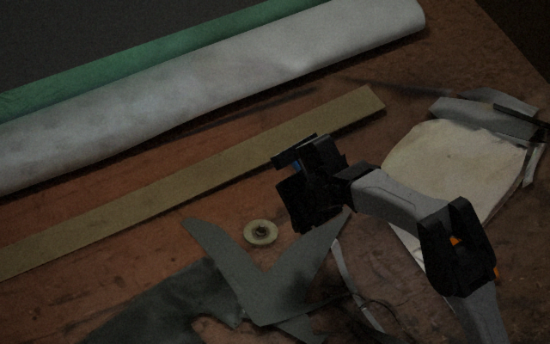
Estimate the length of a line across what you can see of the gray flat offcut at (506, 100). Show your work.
Physical span ≈ 15.3 cm
Endpoints: (467, 90), (538, 109)
Span in pixels = √((538 − 467)² + (109 − 90)²) = 73 px
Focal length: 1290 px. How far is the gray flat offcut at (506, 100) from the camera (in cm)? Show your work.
Depth = focal length × physical span / span in pixels = 1290 × 15.3 / 73 = 270.4 cm
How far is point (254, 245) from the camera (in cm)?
241.4
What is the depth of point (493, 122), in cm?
263.3
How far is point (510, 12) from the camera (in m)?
2.895
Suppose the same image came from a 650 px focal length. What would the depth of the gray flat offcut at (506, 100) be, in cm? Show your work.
Depth = focal length × physical span / span in pixels = 650 × 15.3 / 73 = 136.2 cm
